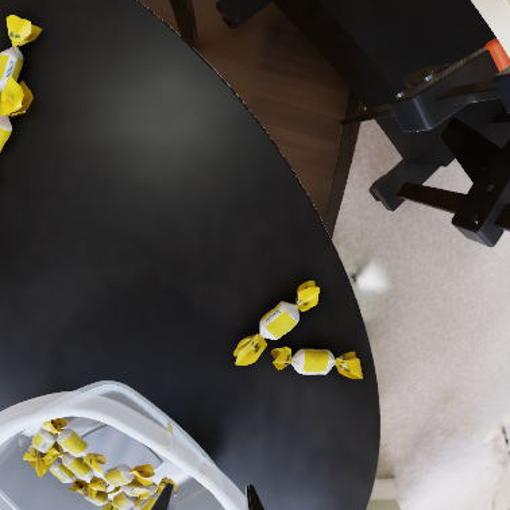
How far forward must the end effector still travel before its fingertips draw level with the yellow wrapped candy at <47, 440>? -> Close to 9 centimetres.
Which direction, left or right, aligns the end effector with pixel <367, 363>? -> I'm going with right.
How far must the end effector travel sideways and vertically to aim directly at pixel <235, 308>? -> Roughly 1 centimetre to the right and 7 centimetres up.
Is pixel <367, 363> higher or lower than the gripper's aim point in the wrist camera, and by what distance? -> You need 3 centimetres up.
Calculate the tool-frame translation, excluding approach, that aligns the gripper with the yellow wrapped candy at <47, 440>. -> Aligning the claw with the yellow wrapped candy at <47, 440> in the tool frame takes 12 centimetres to the left and 3 centimetres down.
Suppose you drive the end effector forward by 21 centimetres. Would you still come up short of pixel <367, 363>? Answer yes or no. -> no
